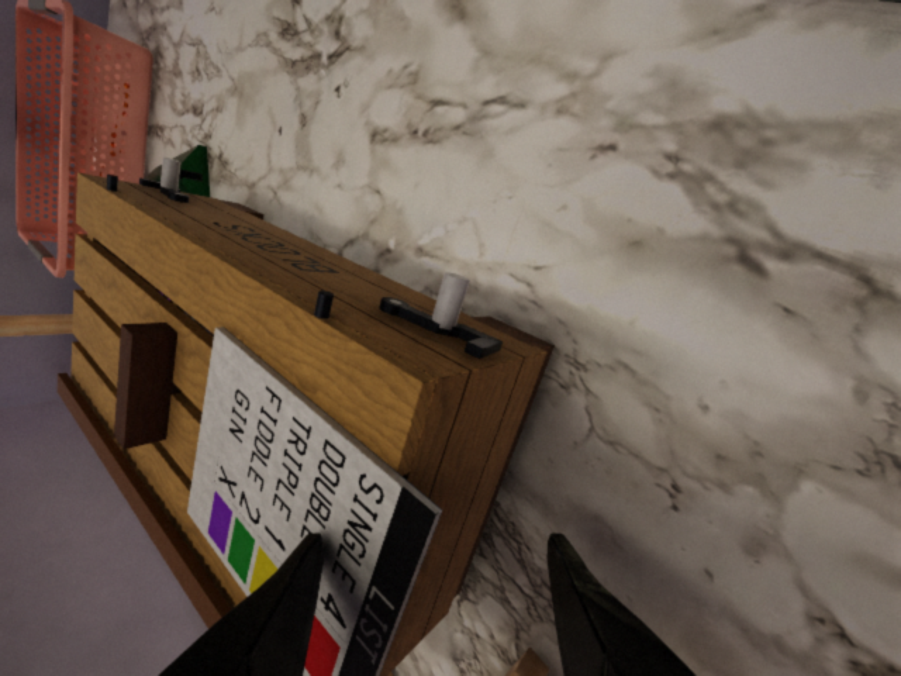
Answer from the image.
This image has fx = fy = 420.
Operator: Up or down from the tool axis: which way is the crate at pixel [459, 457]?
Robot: up
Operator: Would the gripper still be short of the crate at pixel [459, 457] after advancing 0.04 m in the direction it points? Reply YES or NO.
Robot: NO
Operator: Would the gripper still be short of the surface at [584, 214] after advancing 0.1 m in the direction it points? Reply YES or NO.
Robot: NO
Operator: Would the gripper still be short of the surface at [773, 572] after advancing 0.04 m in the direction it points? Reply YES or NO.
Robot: NO
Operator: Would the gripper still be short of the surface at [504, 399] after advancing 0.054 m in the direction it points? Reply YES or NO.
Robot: NO
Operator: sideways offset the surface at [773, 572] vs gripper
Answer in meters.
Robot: right: 0.151 m
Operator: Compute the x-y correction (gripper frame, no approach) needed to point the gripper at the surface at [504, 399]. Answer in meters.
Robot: right: 0.032 m / up: 0.059 m
